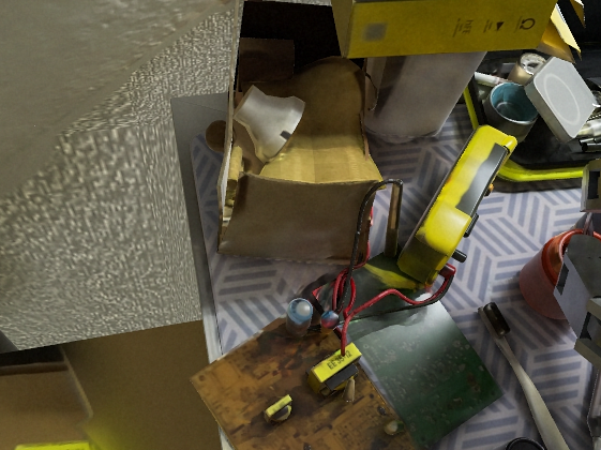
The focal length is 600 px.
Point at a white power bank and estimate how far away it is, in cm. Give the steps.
Pixel: (549, 83)
Endpoints: (540, 66), (582, 127)
Size in the image = √((582 - 540)² + (127 - 66)²) = 74 px
Physical size ≈ 7.5 cm
Distance = focal length × physical size / size in the image = 600 × 7.5 / 74 = 60.8 cm
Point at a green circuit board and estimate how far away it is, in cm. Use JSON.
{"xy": [412, 379], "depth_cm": 50.7}
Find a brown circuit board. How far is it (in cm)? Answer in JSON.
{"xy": [289, 394], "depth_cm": 49.7}
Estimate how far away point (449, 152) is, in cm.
63.1
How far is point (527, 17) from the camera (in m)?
0.484
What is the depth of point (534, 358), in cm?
53.1
